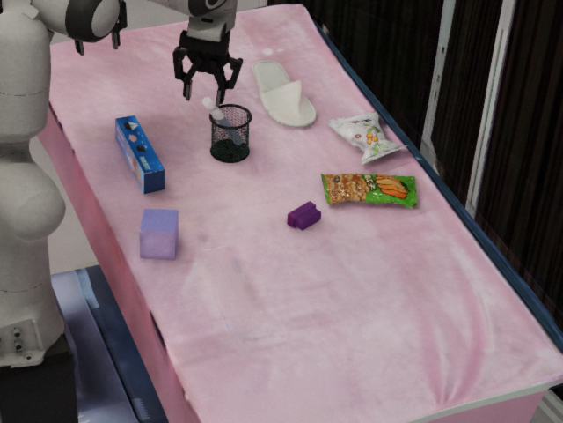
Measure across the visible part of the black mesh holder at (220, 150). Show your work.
True size ≈ 12.7 cm
Opposite edges: (230, 103), (230, 163)
Size in the image = 163 - 103 = 60 px
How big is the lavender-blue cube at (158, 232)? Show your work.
True size ≈ 9.9 cm
Opposite edges: (158, 209), (158, 259)
Size in the image = 259 - 209 = 50 px
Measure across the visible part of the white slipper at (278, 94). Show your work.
True size ≈ 9.8 cm
Opposite edges: (263, 103), (300, 83)
Size in the image = √((300 - 263)² + (103 - 83)²) = 42 px
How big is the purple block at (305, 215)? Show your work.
True size ≈ 6.4 cm
Opposite edges: (289, 225), (316, 209)
Size in the image = √((316 - 289)² + (225 - 209)²) = 31 px
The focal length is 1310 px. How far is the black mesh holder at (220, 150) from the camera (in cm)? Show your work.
Distance = focal length × true size / size in the image = 1310 × 12.7 / 60 = 277.3 cm
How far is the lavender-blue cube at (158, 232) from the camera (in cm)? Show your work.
Distance = focal length × true size / size in the image = 1310 × 9.9 / 50 = 259.4 cm
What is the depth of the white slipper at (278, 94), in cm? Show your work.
Distance = focal length × true size / size in the image = 1310 × 9.8 / 42 = 305.7 cm
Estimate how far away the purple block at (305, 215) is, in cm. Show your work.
Distance = focal length × true size / size in the image = 1310 × 6.4 / 31 = 270.5 cm
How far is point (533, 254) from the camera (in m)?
3.08
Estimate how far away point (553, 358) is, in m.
2.38
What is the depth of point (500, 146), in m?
3.07
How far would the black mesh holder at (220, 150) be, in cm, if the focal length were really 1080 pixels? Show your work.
Distance = focal length × true size / size in the image = 1080 × 12.7 / 60 = 228.6 cm
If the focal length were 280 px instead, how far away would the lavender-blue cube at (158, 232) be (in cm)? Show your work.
Distance = focal length × true size / size in the image = 280 × 9.9 / 50 = 55.4 cm
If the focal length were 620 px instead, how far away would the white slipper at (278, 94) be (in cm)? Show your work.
Distance = focal length × true size / size in the image = 620 × 9.8 / 42 = 144.7 cm
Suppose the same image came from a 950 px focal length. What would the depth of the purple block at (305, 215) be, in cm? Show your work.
Distance = focal length × true size / size in the image = 950 × 6.4 / 31 = 196.1 cm
